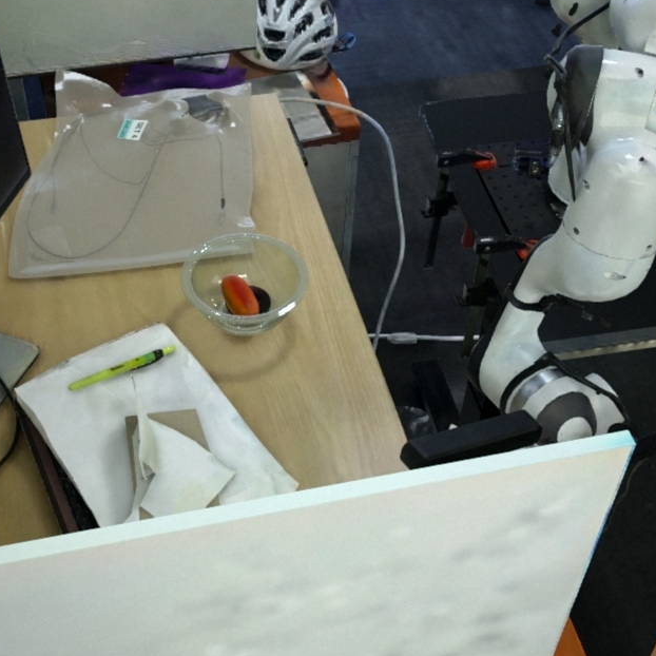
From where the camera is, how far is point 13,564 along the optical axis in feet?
2.535

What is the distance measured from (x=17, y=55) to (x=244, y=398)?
0.888 metres

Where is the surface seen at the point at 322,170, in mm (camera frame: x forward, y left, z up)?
(2297, 12, 313)

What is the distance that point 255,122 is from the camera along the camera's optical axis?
198.1 centimetres

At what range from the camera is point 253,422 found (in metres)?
1.536

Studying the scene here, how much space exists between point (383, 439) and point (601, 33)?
24.39 inches

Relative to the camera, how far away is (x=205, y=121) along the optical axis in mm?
1931

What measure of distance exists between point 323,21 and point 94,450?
1.223 m

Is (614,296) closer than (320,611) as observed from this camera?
No

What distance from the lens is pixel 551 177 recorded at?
1796 mm

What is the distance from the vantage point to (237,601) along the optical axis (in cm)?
88.2

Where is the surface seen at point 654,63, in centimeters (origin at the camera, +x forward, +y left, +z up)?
(127.9, -36.1, 29.2)

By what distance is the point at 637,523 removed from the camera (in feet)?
7.569

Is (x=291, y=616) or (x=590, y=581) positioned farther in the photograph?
(x=590, y=581)

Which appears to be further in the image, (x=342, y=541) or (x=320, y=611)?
(x=320, y=611)

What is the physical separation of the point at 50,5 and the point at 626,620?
1.526 meters

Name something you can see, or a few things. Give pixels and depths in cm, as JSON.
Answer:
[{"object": "yellow-green pen", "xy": [104, 374], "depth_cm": 150.2}, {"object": "clear bowl", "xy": [240, 254], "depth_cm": 168.3}, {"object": "crumpled white sheet", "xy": [162, 486], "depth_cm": 139.2}, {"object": "translucent plastic bag", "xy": [98, 168], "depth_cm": 185.6}]

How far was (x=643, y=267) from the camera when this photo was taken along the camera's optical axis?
1.298 m
